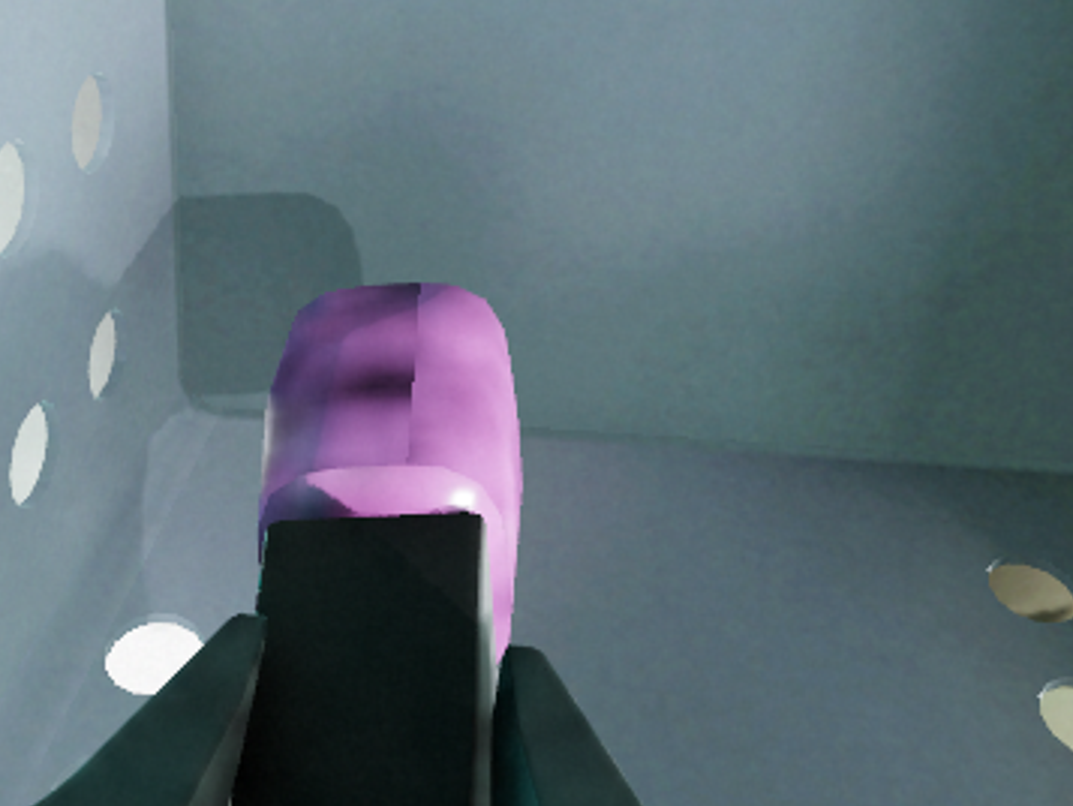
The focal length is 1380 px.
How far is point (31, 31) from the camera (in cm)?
13.7
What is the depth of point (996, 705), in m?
0.16
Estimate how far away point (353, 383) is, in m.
0.13
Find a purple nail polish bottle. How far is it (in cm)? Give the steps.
Location: (401, 401)
Endpoints: (262, 458), (519, 477)
Span in the image = √((519 - 262)² + (477 - 458)²) = 258 px
Physical span ≈ 2.5 cm
Distance = focal length × physical span / span in the image = 1380 × 2.5 / 258 = 13.4 cm
